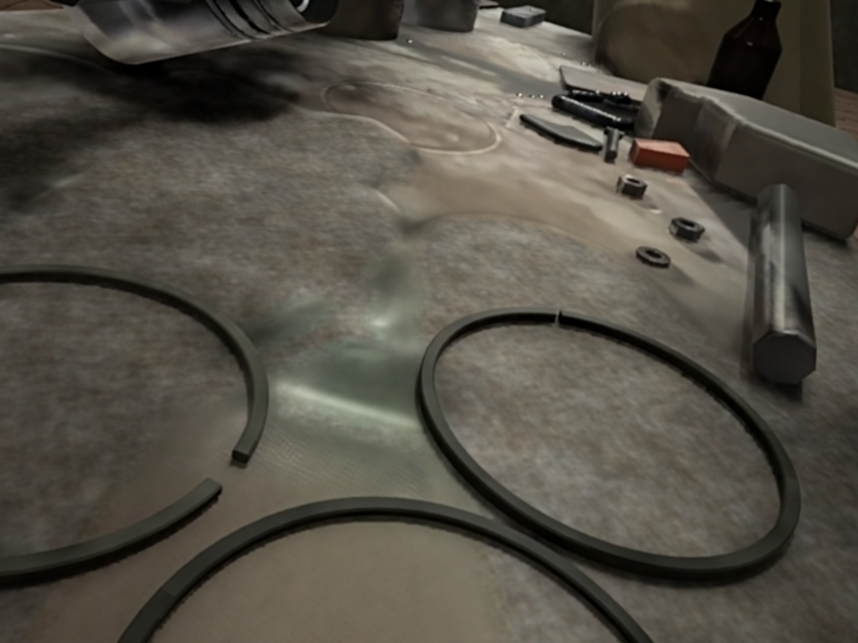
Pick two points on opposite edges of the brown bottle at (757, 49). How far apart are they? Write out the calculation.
True size ≈ 4.8 cm
Edges: (722, 36), (779, 58)
Size in the image = √((779 - 722)² + (58 - 36)²) = 61 px
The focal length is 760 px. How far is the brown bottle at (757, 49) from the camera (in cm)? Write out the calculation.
Depth = focal length × true size / size in the image = 760 × 4.8 / 61 = 59.8 cm
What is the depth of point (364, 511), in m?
0.172
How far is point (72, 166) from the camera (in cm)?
30.1
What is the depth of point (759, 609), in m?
0.175
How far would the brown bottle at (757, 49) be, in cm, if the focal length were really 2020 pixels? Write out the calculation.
Depth = focal length × true size / size in the image = 2020 × 4.8 / 61 = 159.0 cm
